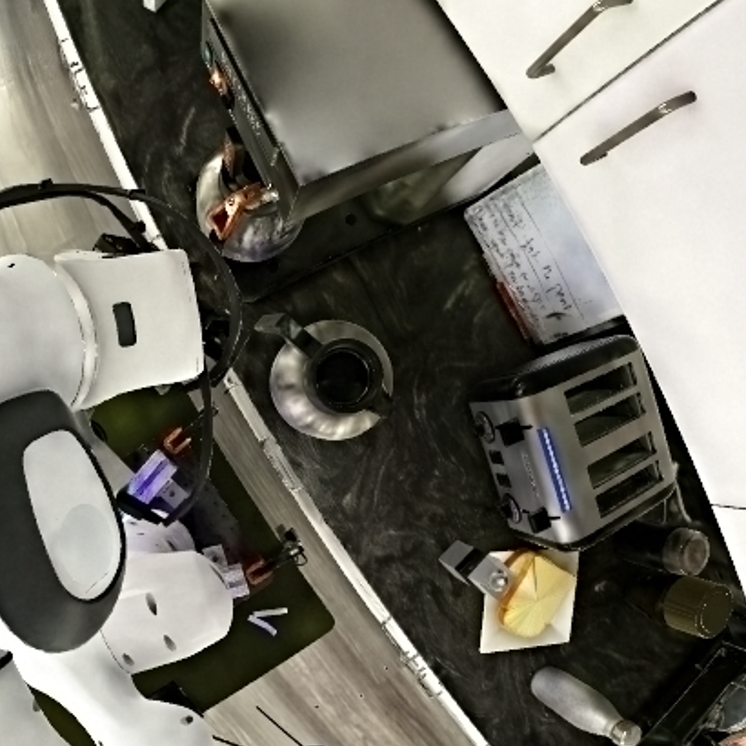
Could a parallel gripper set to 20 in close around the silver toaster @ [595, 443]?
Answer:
yes
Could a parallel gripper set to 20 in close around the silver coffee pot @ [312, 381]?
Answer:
yes
